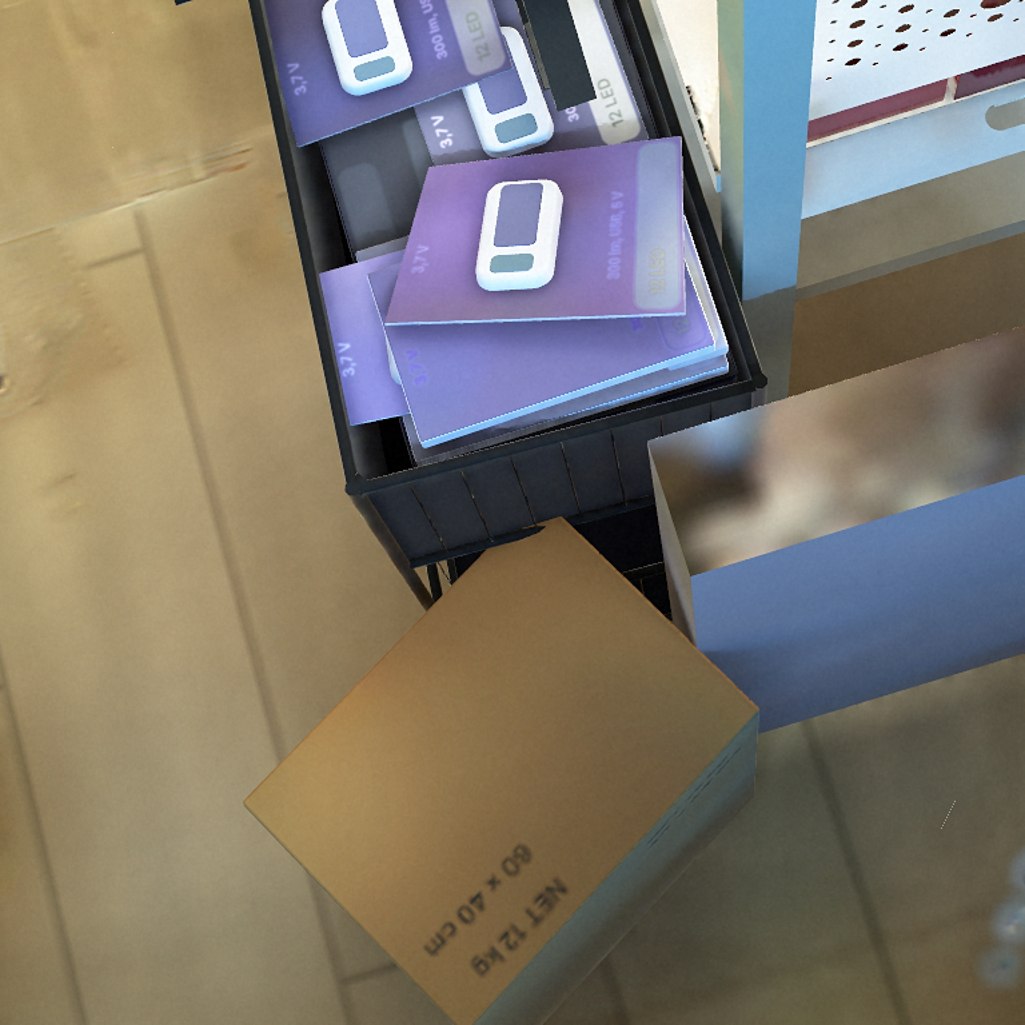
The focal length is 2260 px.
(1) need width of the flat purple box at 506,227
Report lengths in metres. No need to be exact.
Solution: about 0.2 m
